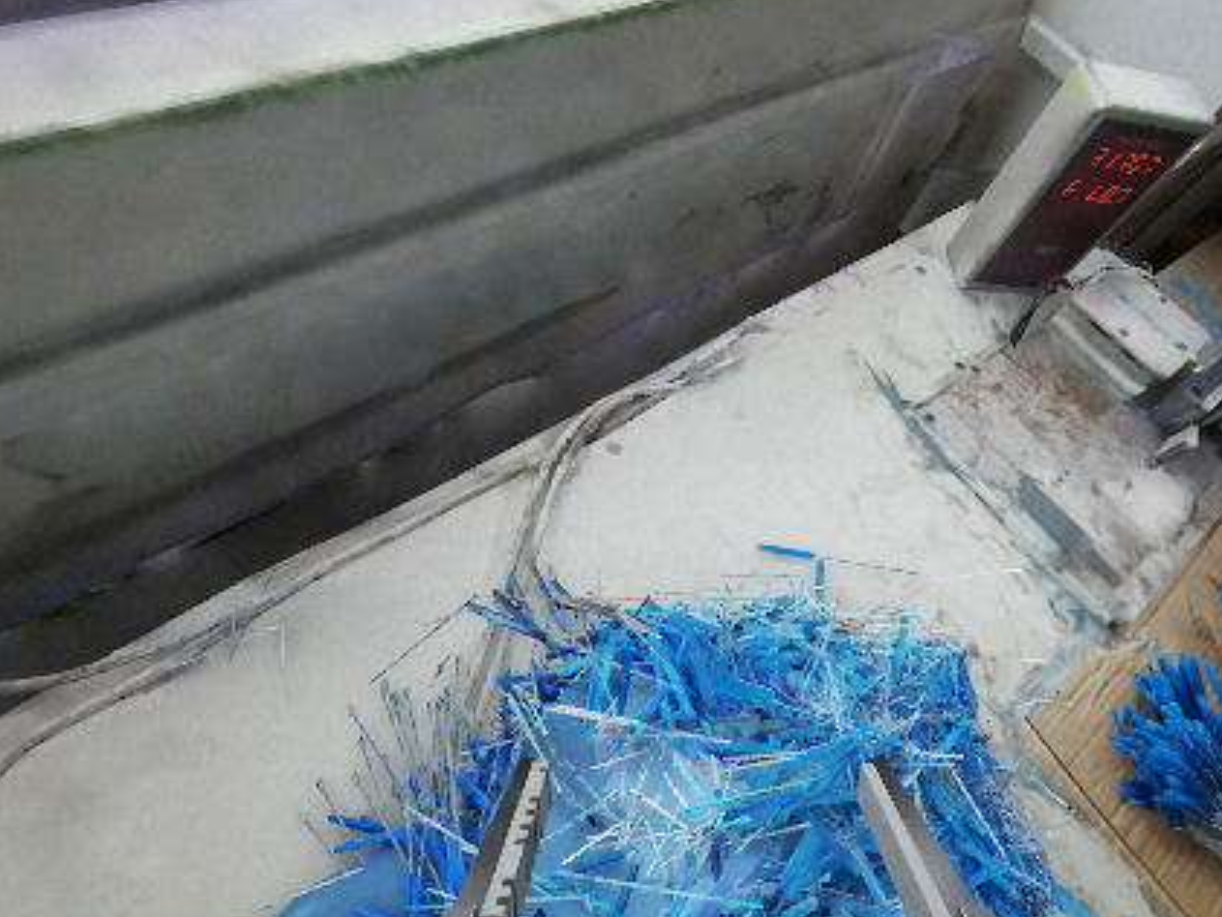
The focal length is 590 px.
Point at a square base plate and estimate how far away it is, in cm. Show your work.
Position in the image: (1072, 474)
Endpoints: (1008, 342), (1201, 534)
Size in pixels = √((1201 − 1008)² + (534 − 342)²) = 272 px
Physical size ≈ 23.4 cm
Distance = focal length × physical size ÷ size in pixels = 590 × 23.4 ÷ 272 = 50.8 cm
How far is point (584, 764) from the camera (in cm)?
26.9
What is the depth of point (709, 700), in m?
0.25
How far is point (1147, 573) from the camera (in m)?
0.48
